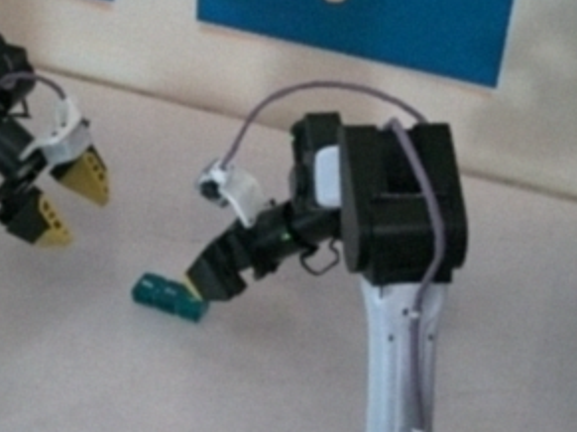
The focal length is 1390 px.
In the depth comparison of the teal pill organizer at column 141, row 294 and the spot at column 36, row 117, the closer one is the teal pill organizer at column 141, row 294.
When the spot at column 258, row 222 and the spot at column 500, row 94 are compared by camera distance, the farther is the spot at column 500, row 94.
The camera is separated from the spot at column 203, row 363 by one hundred fifty-five centimetres.
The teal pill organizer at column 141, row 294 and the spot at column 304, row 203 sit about thirty centimetres from each other.
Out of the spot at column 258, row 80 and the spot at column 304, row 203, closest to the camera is the spot at column 304, row 203.
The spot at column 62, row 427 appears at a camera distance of one hundred forty-five centimetres.
